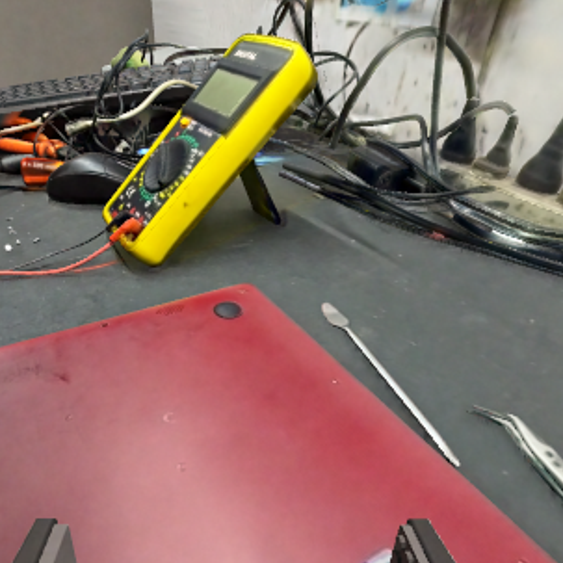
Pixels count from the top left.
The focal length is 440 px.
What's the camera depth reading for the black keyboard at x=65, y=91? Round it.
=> 56 cm
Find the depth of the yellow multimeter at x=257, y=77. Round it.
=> 35 cm
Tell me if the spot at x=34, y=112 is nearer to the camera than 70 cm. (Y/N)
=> Y
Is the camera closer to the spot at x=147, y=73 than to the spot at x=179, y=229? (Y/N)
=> N
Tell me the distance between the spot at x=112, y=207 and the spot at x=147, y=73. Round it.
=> 30 cm
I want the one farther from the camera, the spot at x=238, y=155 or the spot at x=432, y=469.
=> The spot at x=238, y=155
